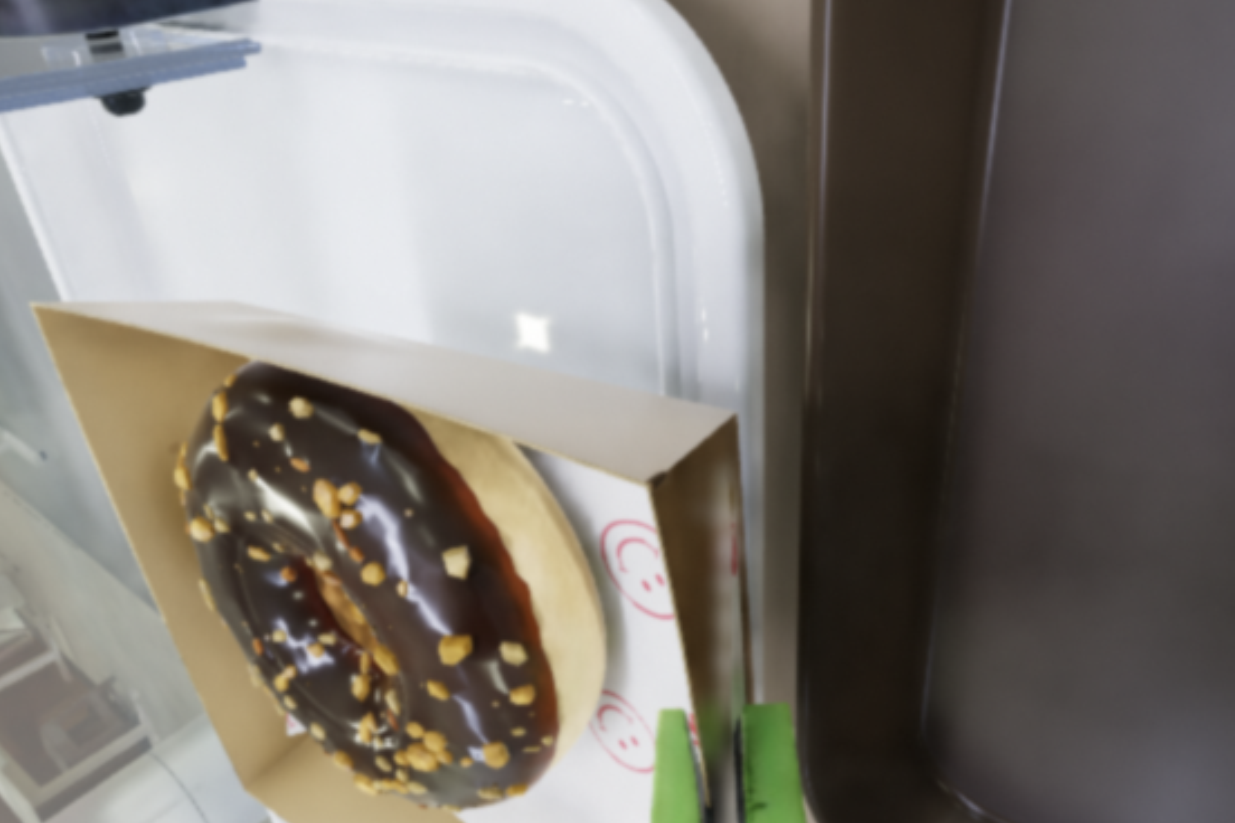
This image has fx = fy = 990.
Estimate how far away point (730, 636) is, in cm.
14.5
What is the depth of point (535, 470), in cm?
16.9
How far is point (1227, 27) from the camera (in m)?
0.126
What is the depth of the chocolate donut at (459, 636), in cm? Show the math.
Physical size ~ 8.5 cm
Edge pixels: (212, 394), (569, 751)
Size in pixels = sqrt((569 - 212)**2 + (751 - 394)**2) = 505 px
Distance from the camera = focal length * physical size / size in pixels = 990 * 8.5 / 505 = 16.7 cm
